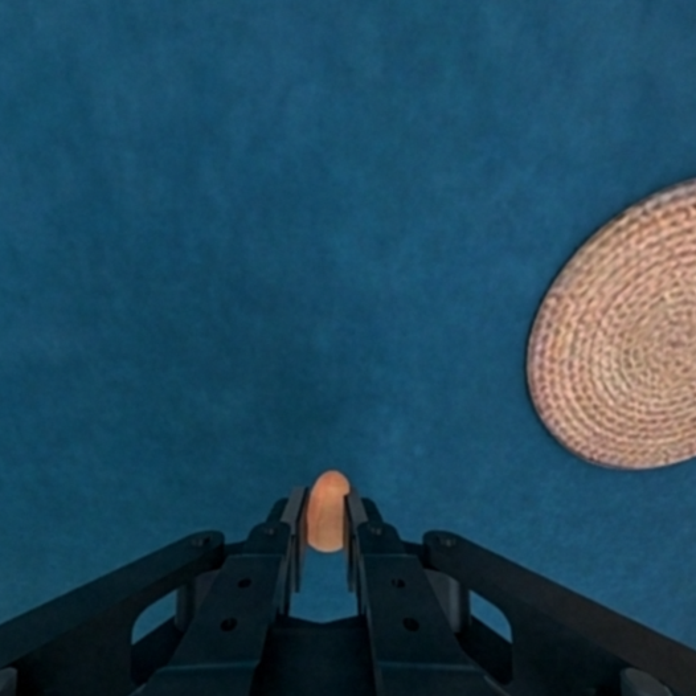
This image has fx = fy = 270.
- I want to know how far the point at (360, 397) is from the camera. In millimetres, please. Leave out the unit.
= 165
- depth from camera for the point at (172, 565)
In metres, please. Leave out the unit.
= 0.053
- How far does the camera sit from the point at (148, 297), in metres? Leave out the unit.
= 0.146
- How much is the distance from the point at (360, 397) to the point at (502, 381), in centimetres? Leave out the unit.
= 8.7
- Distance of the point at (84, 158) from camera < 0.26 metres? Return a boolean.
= true
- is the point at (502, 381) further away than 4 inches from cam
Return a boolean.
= true
